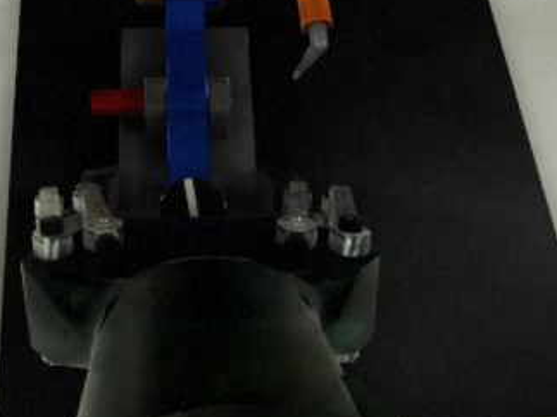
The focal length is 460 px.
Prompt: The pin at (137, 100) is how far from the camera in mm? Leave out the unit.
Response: 193

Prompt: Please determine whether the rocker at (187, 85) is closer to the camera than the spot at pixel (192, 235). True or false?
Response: False.

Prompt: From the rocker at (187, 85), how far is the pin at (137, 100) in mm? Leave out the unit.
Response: 23

